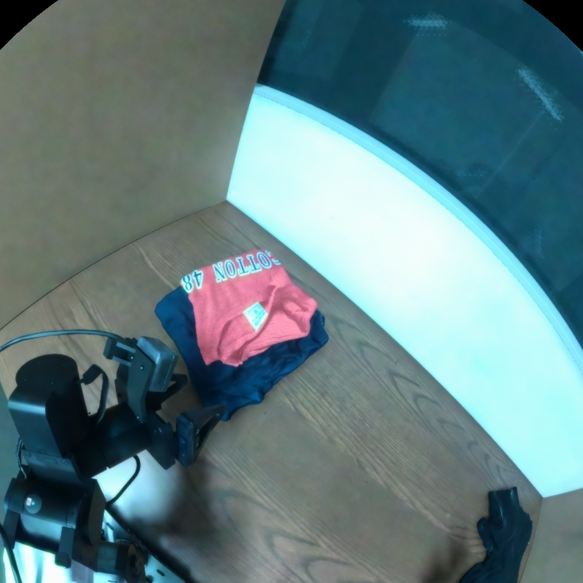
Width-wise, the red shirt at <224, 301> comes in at 7.4 in.
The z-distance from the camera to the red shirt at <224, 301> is 18.5 in.
